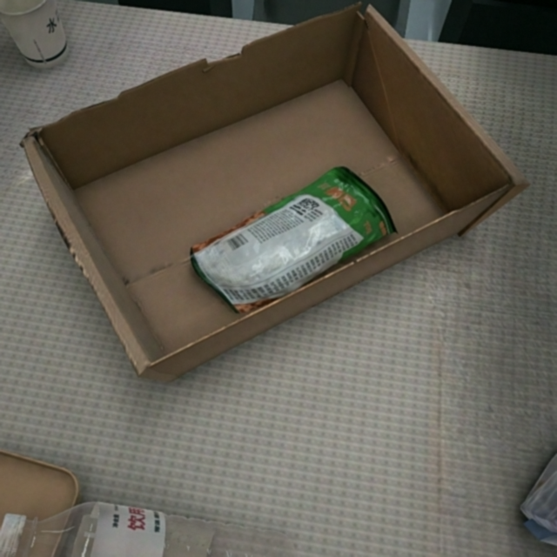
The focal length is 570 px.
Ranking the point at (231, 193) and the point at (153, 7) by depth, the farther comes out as the point at (153, 7).
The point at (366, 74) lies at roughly 24.8 in from the camera.
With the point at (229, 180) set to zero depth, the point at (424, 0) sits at 25.9 in.
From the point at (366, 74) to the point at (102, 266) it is 14.3 in.
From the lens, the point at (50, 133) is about 20.4 in away.
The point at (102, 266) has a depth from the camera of 18.7 in.
